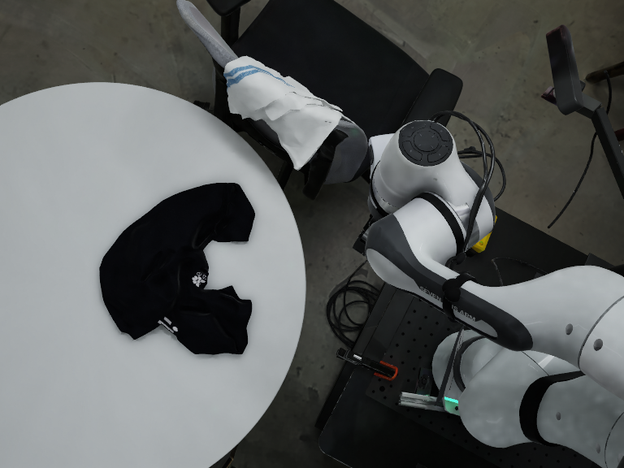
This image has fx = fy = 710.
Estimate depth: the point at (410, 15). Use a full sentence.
From where the picture was taken, the point at (410, 15) is about 2.42m away.
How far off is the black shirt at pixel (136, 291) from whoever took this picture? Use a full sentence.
The picture puts the black shirt at pixel (136, 291) at a depth of 1.44m.
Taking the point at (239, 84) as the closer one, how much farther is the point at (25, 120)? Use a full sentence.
In this image, the point at (25, 120) is behind the point at (239, 84) by roughly 0.24m.
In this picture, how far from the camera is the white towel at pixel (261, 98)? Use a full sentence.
The depth of the white towel at pixel (261, 98) is 1.30m.
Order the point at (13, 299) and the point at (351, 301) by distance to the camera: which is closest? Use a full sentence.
From the camera's viewpoint, the closer of the point at (13, 299) and the point at (351, 301) is the point at (13, 299).
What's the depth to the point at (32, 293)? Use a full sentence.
The camera is separated from the point at (32, 293) by 1.49m.
